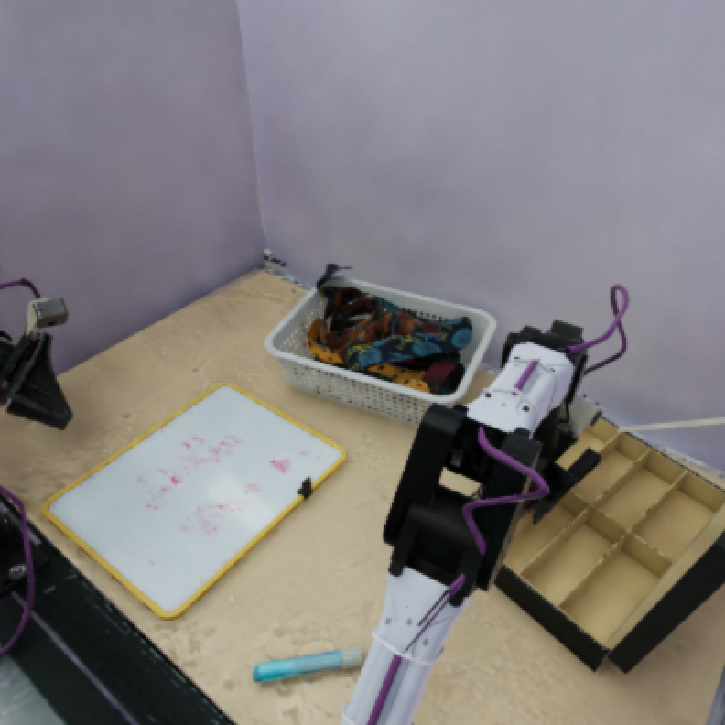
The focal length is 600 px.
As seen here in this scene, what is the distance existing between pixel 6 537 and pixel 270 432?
387 millimetres

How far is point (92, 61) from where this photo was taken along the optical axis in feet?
3.173

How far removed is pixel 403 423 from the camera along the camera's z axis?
100.6cm

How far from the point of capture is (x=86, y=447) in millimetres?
966

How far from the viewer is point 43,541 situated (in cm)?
84.4

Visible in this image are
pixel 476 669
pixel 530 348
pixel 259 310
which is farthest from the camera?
pixel 259 310

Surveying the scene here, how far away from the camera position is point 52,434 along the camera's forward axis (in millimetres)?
989

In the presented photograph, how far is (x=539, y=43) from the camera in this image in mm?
825

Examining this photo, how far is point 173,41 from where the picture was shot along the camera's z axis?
3.464 feet

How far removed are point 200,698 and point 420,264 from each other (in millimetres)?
799

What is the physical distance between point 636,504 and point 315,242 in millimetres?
815

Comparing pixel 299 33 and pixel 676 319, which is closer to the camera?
pixel 676 319

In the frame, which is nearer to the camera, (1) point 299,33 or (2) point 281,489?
(2) point 281,489

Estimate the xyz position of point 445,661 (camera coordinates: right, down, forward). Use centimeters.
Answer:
(9.9, 35.7, 69.2)

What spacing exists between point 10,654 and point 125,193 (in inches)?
29.53

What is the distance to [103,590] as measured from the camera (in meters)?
0.770

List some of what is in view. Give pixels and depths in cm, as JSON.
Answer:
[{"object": "dark blue patterned tie", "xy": [454, 339], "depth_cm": 104.2}, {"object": "light blue marker", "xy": [268, 672], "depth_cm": 66.7}, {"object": "white plastic basket", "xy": [275, 341], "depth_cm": 102.9}, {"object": "whiteboard", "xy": [249, 453], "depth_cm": 94.6}]

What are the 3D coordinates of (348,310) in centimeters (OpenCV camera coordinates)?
(-2.4, -9.1, 108.4)
